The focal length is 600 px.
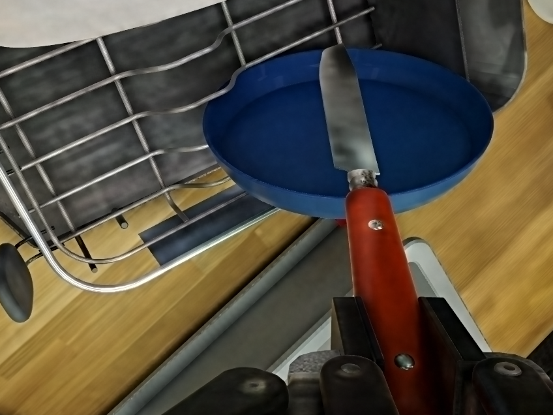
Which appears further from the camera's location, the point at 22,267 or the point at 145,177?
the point at 145,177

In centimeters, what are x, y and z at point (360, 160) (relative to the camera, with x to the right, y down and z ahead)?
(3.0, -1.7, 21.3)

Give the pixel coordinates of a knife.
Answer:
(400,310)

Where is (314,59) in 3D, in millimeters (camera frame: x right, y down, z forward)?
(29, -115, 463)

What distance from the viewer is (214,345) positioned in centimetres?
55.0

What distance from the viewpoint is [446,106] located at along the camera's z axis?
1.402ft

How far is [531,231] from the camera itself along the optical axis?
74.0 centimetres

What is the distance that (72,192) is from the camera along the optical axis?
1.353 feet

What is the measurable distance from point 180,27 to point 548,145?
0.47m

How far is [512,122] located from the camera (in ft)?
2.18

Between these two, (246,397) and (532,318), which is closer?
(246,397)

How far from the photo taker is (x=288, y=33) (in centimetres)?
47.8

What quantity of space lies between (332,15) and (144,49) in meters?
0.15

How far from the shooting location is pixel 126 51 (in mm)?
429

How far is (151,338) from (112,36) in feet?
0.89

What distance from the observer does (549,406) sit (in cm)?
10.3

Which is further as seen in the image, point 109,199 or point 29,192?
point 109,199

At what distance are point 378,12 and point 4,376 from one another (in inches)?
16.70
